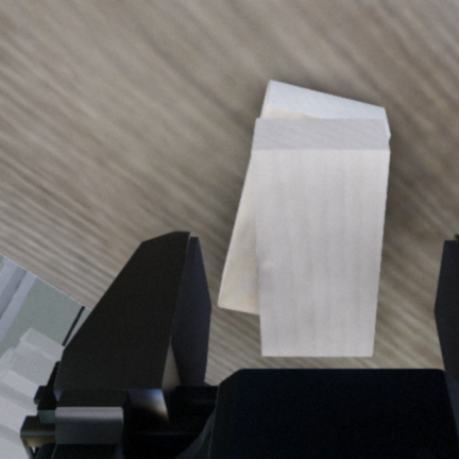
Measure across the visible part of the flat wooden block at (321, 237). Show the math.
Real size ≈ 2.8 cm
Endpoints: (256, 237), (382, 237)
Apparent size = 382 − 256 = 126 px
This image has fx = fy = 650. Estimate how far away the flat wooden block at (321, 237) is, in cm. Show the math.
Depth = focal length × real size / apparent size = 650 × 2.8 / 126 = 14.4 cm
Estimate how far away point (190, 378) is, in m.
0.122
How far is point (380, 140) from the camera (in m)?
0.135
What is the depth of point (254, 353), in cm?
20.8
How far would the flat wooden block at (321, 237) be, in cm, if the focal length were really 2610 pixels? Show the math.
Depth = focal length × real size / apparent size = 2610 × 2.8 / 126 = 58.0 cm
